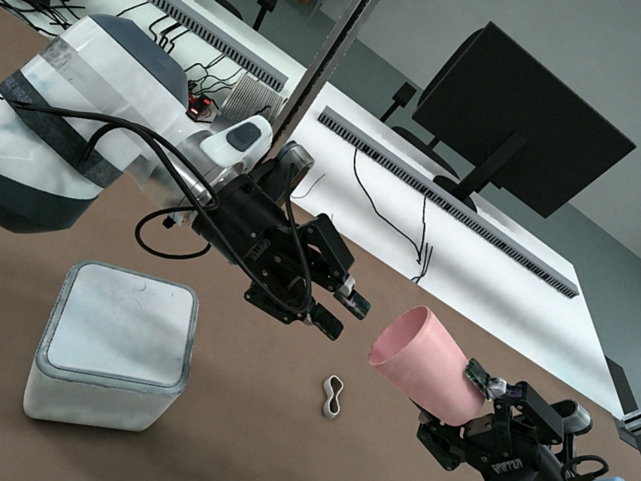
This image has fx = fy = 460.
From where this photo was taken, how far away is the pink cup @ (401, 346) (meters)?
0.495
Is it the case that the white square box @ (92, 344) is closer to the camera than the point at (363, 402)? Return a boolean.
true
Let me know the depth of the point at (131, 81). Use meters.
0.333
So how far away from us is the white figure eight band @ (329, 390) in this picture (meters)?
0.755
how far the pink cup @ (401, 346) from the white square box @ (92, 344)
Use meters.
0.325
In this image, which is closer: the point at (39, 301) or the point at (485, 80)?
point at (39, 301)
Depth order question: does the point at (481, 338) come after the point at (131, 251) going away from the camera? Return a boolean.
true
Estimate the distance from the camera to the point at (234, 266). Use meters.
0.828
